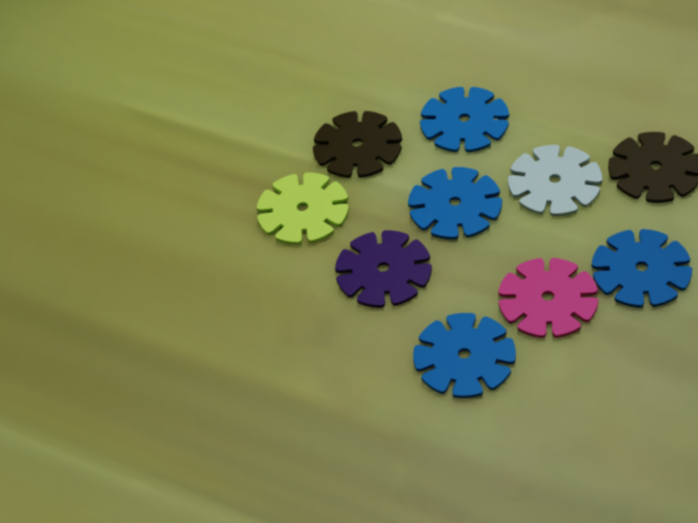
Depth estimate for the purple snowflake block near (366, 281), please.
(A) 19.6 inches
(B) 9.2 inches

A

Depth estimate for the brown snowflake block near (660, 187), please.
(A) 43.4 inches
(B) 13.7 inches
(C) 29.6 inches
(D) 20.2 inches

D

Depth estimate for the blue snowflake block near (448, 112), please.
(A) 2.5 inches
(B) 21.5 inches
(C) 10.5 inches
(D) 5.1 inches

B

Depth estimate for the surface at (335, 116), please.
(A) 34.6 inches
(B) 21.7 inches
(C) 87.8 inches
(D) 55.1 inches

B

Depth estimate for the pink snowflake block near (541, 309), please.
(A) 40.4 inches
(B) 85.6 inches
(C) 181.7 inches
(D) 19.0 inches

D

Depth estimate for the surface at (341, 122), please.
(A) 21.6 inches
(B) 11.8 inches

A

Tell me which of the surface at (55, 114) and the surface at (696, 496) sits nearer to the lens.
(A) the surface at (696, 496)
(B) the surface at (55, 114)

A

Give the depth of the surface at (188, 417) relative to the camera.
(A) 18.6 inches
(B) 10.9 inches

A

